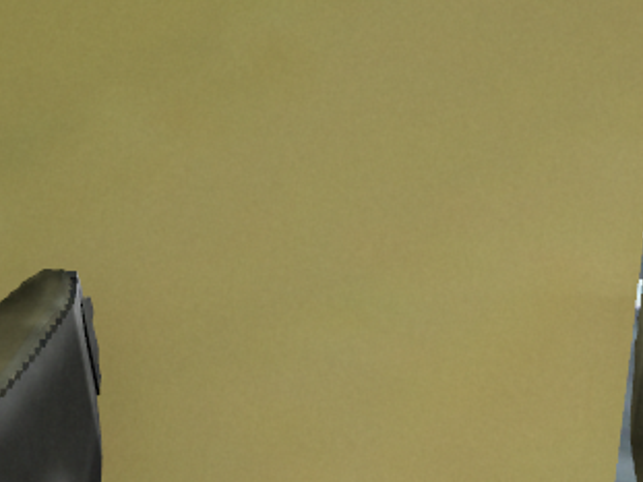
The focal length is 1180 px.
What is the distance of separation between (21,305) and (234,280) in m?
0.02

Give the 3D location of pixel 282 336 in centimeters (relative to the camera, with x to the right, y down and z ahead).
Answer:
(-0.3, 0.8, 9.7)

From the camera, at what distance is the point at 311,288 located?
0.325ft

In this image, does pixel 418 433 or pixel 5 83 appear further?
pixel 5 83

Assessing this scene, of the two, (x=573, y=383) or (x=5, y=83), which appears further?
(x=5, y=83)

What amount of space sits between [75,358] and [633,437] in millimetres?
43

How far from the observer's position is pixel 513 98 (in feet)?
0.34

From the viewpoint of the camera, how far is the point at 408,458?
91 millimetres

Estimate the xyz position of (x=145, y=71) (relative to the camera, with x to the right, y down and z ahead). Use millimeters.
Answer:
(-16, -16, 112)

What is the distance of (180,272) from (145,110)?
0.057ft

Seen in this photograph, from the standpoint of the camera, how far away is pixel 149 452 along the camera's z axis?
0.09m

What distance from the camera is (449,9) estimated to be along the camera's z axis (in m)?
0.11

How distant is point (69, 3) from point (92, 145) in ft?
0.06

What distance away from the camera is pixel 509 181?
3.99 inches

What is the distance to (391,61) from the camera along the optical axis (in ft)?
0.36

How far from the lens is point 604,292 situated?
0.313ft

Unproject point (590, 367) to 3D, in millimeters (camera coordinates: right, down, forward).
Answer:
(21, 10, 93)

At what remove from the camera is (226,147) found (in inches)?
4.21
